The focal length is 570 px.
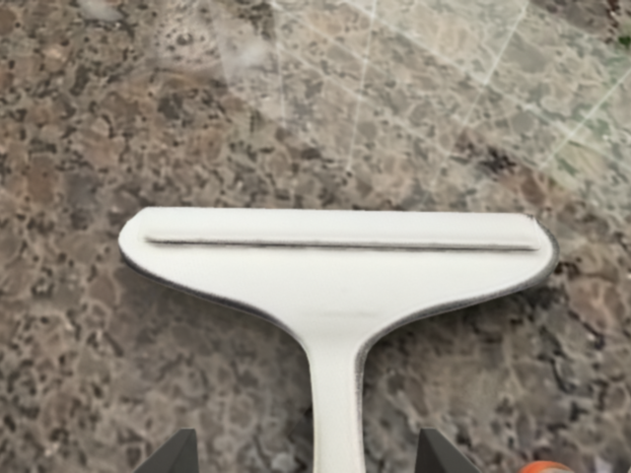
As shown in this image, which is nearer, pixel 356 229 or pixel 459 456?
pixel 459 456

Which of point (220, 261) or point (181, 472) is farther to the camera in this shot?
point (220, 261)

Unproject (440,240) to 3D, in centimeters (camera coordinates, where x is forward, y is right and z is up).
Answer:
(17.8, 3.9, -0.1)

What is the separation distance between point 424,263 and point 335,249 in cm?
2.7

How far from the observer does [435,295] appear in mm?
170

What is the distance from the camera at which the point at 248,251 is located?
17.6 centimetres

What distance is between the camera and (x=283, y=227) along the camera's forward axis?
0.180 m

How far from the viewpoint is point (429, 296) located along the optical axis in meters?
0.169

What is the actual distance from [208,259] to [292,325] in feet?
0.111

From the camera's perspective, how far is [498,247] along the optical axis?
0.579ft

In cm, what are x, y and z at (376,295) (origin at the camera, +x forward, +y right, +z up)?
(17.0, 1.8, -1.7)

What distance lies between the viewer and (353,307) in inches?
6.60

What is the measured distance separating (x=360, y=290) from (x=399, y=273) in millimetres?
13

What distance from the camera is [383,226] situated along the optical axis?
0.592 ft

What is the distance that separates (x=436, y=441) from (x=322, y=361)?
0.065 m

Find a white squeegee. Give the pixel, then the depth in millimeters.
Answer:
[267, 258], 175 millimeters

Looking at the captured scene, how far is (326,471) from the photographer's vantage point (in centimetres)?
14.6
